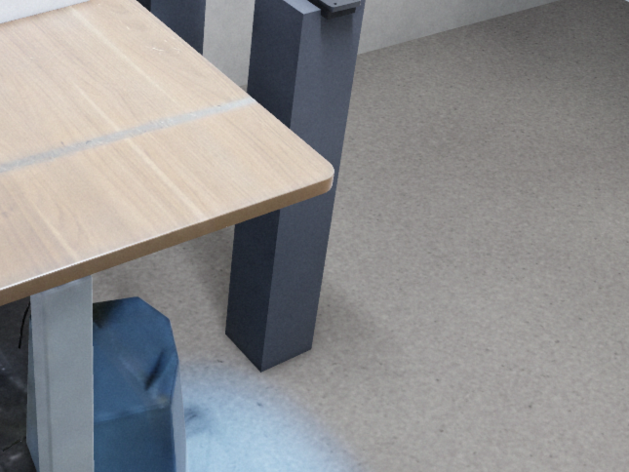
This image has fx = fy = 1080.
From the lens, the surface at [378, 102] is about 3.33 m away.
The z-distance from the camera to the surface at [179, 200] is 1.38 m.
The surface at [206, 465] and the surface at [604, 211] are 1.42 m apart.
In camera coordinates, the surface at [604, 211] has a depth of 3.01 m.
Of the surface at [206, 465] and the surface at [513, 353], the camera is farther from the surface at [513, 353].
A straight line from the surface at [378, 102] to the surface at [513, 353] would be 1.09 m long.
